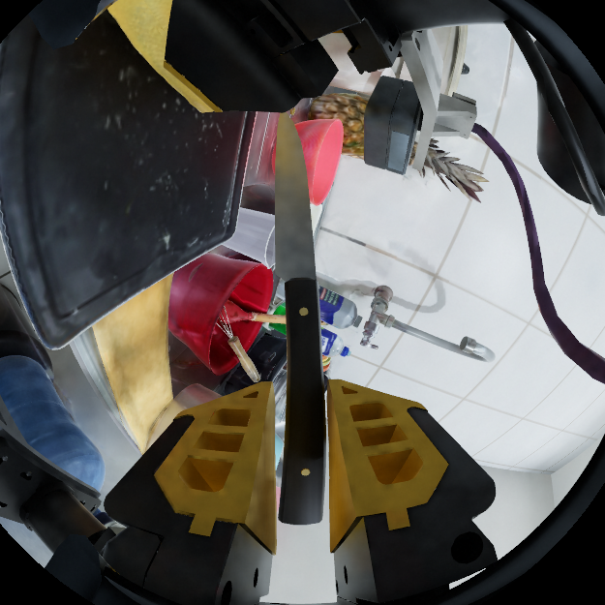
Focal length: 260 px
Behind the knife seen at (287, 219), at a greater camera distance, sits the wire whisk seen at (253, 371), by 40.2 centimetres.
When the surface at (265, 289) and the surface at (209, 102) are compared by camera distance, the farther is the surface at (265, 289).
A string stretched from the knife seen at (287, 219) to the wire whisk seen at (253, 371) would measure 44.9 centimetres.
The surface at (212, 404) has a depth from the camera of 7.0 centimetres.
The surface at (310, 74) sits 6.0 centimetres from the camera.
